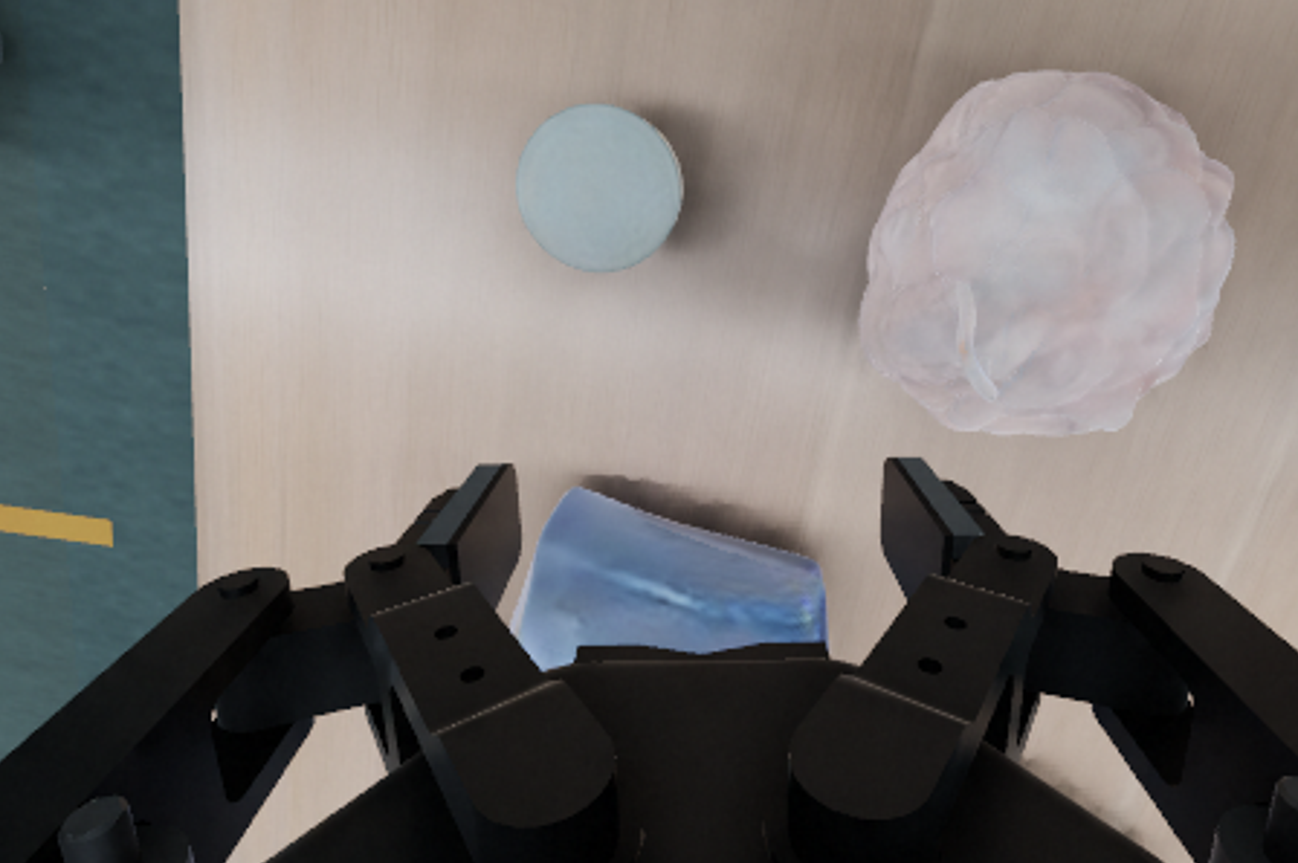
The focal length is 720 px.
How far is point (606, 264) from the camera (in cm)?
24.0
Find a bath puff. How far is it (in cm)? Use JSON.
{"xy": [1032, 186], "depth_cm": 20.8}
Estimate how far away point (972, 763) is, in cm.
7.0
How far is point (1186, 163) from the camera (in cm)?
20.9
